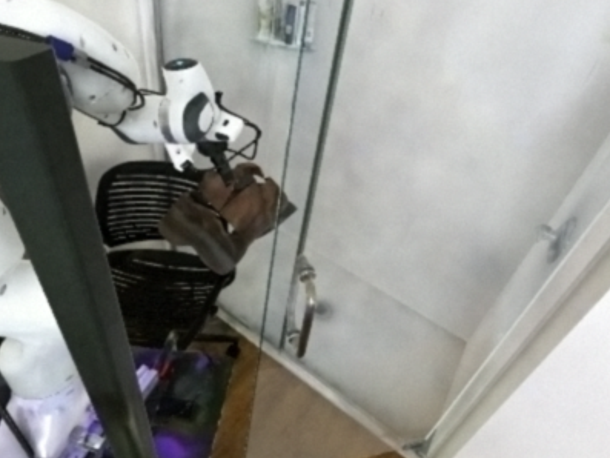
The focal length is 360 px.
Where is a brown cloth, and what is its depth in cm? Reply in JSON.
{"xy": [255, 219], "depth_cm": 104.0}
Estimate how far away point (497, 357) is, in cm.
125.1
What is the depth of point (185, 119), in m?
0.70
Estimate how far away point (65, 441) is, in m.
0.64
